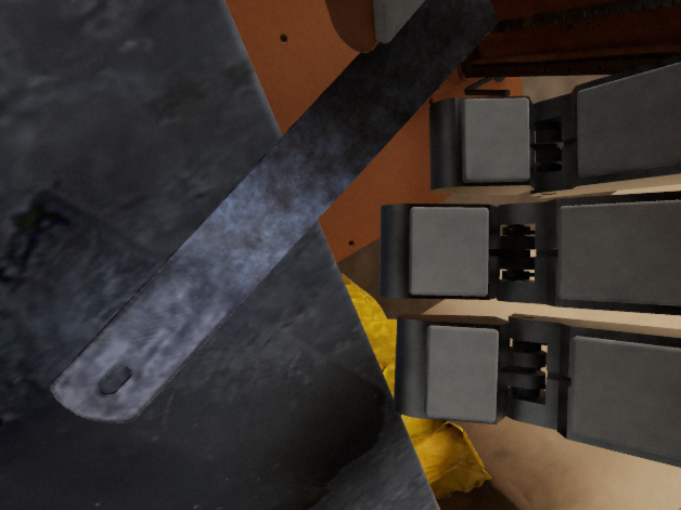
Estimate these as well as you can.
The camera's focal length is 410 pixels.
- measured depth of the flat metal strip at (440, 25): 13.0 cm.
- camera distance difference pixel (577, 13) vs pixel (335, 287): 26.2 cm.
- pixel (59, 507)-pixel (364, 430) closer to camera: Pixel (59, 507).
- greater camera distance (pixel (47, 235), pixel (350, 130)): Pixel (47, 235).
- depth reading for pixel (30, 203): 14.6 cm.
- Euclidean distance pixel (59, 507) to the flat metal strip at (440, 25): 26.2 cm.
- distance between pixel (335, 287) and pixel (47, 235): 12.5 cm.
